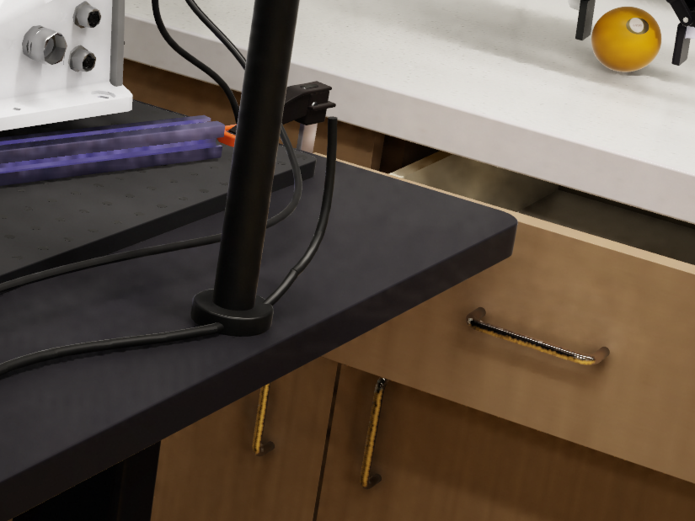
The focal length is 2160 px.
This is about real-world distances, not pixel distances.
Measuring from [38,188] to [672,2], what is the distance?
0.682 metres

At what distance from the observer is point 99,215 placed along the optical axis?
4.503 feet

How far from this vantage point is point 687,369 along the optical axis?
156.5 centimetres

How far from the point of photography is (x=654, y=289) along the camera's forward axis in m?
1.562

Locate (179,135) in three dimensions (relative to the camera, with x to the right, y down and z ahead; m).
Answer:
(-0.115, -0.086, 1.487)

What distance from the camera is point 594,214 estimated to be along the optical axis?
205.2 cm

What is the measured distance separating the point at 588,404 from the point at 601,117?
264 mm

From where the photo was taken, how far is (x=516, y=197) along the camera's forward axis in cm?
200.9

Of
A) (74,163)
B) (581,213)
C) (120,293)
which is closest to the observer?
(120,293)

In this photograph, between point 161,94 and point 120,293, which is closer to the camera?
point 120,293

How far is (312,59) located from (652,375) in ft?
1.345

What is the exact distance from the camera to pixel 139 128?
148.0 centimetres

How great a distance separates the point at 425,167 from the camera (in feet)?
5.862

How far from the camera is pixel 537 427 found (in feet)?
5.355

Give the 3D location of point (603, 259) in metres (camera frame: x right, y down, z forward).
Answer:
(0.187, -0.001, 1.575)

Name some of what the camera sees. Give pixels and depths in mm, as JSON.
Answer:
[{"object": "orange fruit", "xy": [622, 38], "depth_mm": 1873}]

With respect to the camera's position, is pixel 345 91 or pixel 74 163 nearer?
pixel 74 163

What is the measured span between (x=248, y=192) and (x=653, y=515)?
65.2cm
